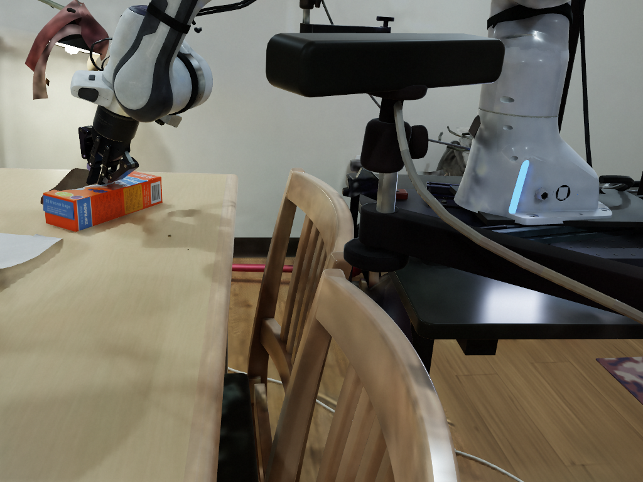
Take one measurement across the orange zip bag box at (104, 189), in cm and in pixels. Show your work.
True size ≈ 22.4 cm
Edges: (44, 210), (151, 174)
Size in pixels = √((151 − 44)² + (210 − 174)²) = 113 px
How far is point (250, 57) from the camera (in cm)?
270.0
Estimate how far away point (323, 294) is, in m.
0.727
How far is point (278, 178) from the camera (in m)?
2.912
